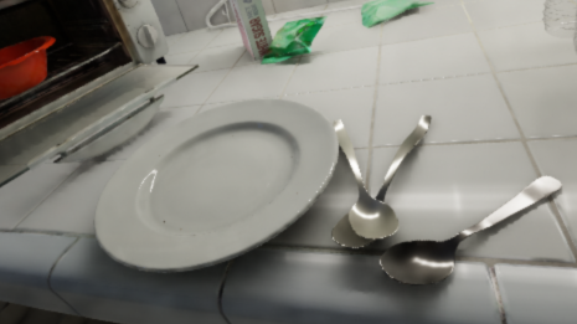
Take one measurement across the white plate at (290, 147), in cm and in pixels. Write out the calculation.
True size ≈ 20.3 cm
Edge pixels: (99, 243), (333, 126)
Size in pixels = √((333 - 99)² + (243 - 126)²) = 262 px
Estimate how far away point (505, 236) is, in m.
0.21
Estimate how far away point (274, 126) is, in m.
0.35
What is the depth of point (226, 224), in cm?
26.7
